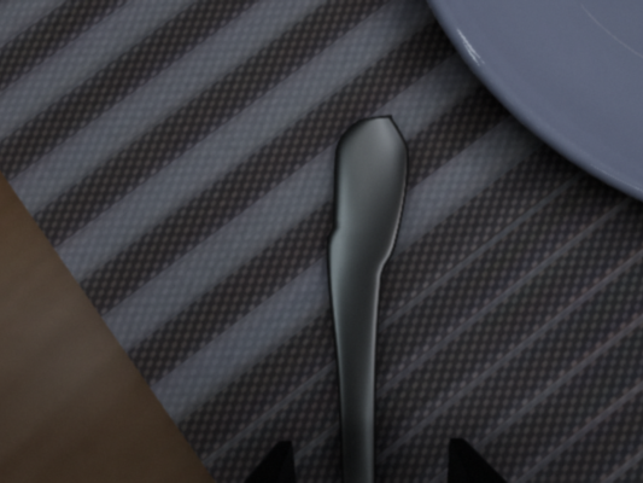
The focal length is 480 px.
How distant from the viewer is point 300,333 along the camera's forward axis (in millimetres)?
124

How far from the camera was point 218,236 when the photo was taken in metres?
0.129

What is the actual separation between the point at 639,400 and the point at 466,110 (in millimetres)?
86

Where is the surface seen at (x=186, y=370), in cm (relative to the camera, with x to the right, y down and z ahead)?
(-3.5, 3.3, 12.6)

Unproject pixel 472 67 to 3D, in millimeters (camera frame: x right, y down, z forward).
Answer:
(35, -41, 110)

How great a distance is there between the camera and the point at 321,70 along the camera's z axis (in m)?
0.131

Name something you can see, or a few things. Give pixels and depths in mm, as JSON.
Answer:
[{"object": "silver table knife", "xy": [364, 149], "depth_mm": 124}]

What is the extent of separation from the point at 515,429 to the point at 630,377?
32 mm

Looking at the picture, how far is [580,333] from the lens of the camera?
11.8cm

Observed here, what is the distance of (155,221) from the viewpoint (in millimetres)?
130

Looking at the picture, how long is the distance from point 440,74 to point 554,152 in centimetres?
3.7

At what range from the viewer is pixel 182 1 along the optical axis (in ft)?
0.446

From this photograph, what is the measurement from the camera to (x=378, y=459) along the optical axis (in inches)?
4.71

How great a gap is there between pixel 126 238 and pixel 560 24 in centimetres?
12.7

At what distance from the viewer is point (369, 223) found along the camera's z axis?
0.399 ft
